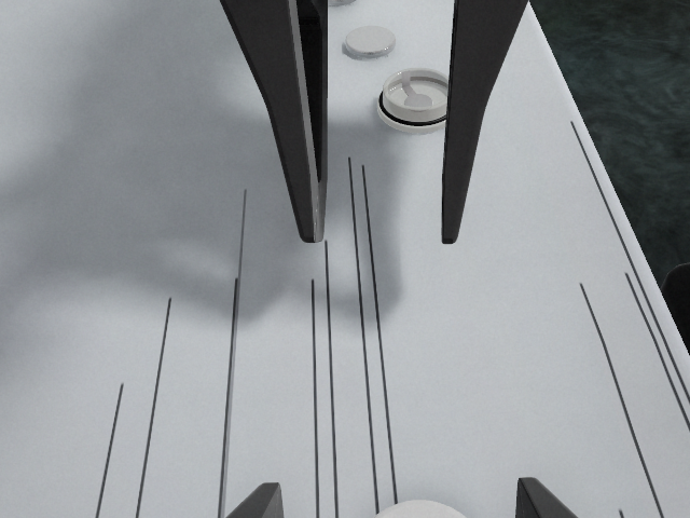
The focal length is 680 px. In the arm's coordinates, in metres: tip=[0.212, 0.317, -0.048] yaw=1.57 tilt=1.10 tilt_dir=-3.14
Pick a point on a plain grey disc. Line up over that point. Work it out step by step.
Plain grey disc: at (380, 38)
Where the gripper would land: below the image
Offset right in the image: about -0.007 m
Offset up in the image: about 0.197 m
Image right, in the arm's axes = (cos(yaw), sin(yaw)) = (cos(1.57), sin(1.57)) = (0.001, 1.000)
Image up, in the arm's axes = (-sin(yaw), cos(yaw)) = (-1.000, 0.001)
Move = offset right * image right + offset up * image up = -0.007 * (0.001, 1.000) + 0.197 * (-1.000, 0.001) = (-0.197, -0.007) m
Target = tip + move = (0.212, 0.317) + (-0.197, -0.007) = (0.015, 0.310) m
Distance to move = sqrt((-0.197)^2 + (-0.007)^2) = 0.197 m
Lined up to begin with (within 0.02 m)? 0.197 >= 0.02, so no
